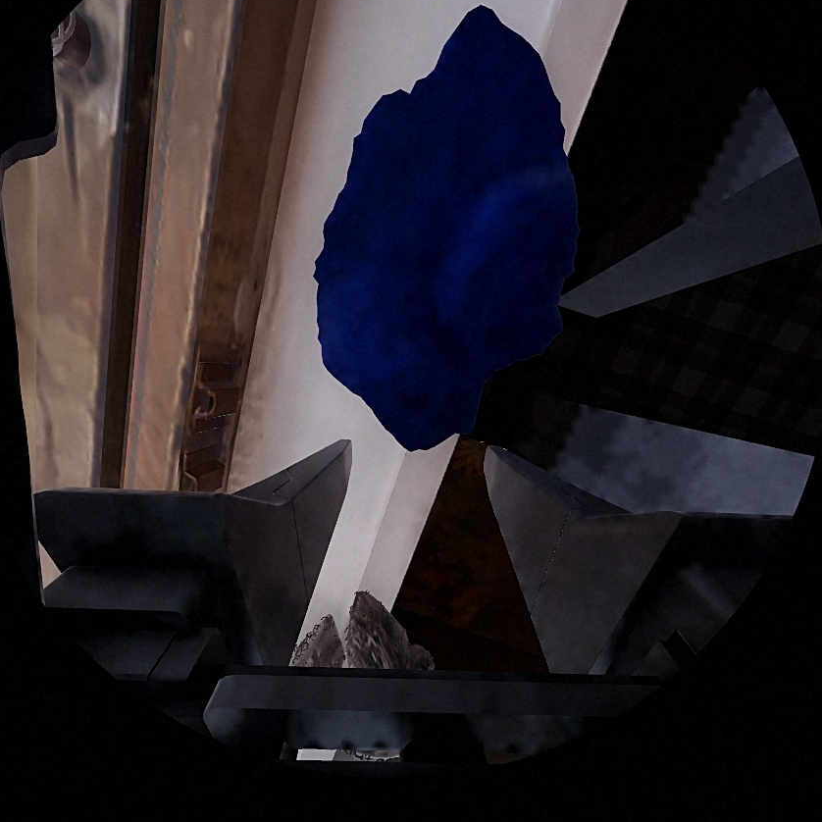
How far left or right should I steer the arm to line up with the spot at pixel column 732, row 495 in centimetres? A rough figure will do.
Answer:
25 cm to the right
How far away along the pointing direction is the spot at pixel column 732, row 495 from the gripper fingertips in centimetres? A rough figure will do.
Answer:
9 cm
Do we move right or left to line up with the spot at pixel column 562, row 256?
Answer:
Right
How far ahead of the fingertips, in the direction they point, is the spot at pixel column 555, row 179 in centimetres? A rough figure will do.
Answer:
2 cm
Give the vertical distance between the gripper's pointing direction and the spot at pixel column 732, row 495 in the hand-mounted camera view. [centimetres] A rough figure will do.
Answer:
9 cm down
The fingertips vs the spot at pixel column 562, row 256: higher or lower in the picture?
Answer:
Lower
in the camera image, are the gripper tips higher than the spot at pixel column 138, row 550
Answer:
Yes
